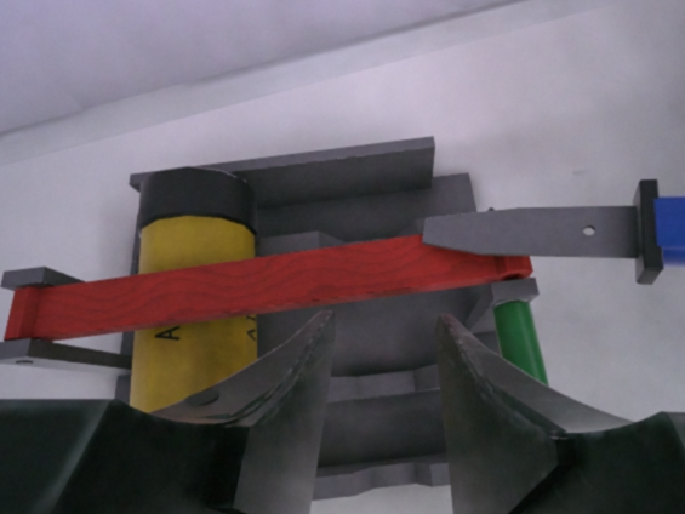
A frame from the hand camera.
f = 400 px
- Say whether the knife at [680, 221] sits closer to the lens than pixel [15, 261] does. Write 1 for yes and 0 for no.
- 1
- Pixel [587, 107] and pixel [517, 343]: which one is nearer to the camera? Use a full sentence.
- Weighing pixel [587, 107] against pixel [517, 343] for camera distance, the nearer is pixel [517, 343].
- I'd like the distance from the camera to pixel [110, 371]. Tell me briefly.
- The camera sees pixel [110, 371] at a depth of 10.1 in.
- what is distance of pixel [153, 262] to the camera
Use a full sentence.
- From the viewpoint of this photo, pixel [153, 262] is 8.5 in away.
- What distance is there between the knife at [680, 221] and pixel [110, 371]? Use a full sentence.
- Measured in 3D, the distance from the knife at [680, 221] to pixel [110, 371] is 11.6 in.
